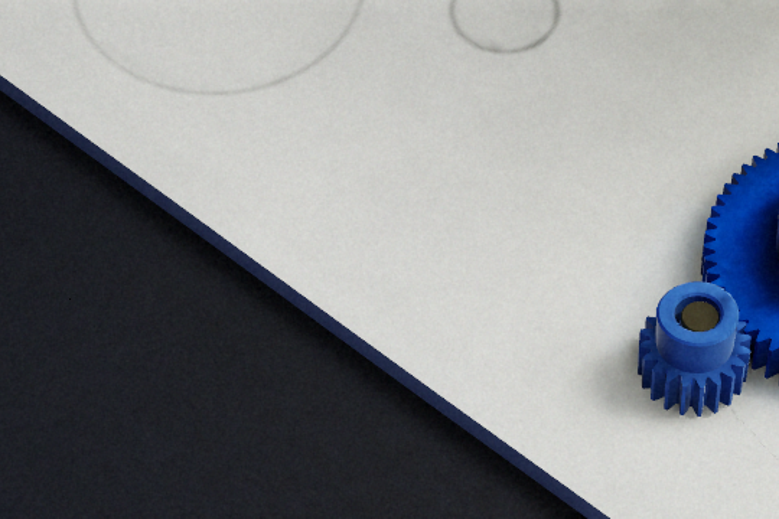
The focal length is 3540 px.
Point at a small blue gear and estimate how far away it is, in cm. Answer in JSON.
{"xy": [723, 348], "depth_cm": 68.5}
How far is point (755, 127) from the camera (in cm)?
73.9
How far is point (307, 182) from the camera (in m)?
0.730
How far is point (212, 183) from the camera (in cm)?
73.0
